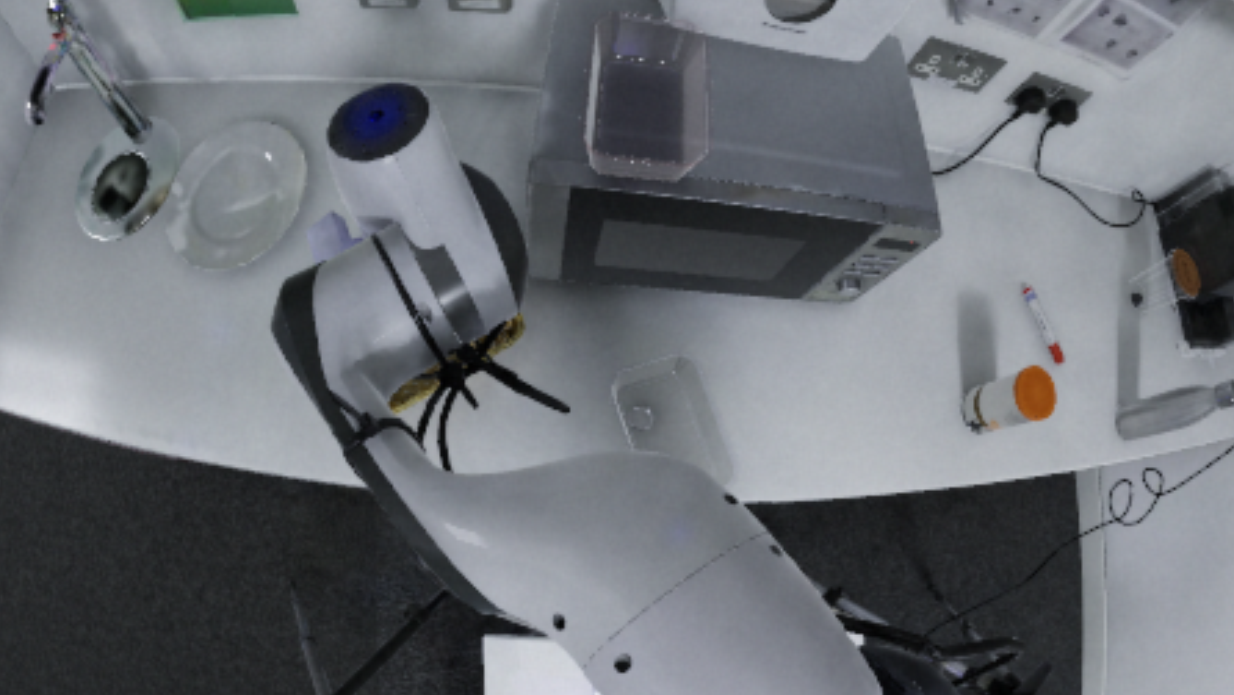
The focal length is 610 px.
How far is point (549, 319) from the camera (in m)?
0.749
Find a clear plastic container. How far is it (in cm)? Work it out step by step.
Pixel: (646, 137)
Edge pixels: (581, 95), (711, 95)
Apparent size = 711 - 581 = 130 px
Real size ≈ 12.0 cm
Distance = focal length * real size / apparent size = 610 * 12.0 / 130 = 56.3 cm
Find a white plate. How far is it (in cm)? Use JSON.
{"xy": [239, 170], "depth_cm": 69.1}
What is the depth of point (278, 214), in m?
0.680
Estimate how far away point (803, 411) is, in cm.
78.9
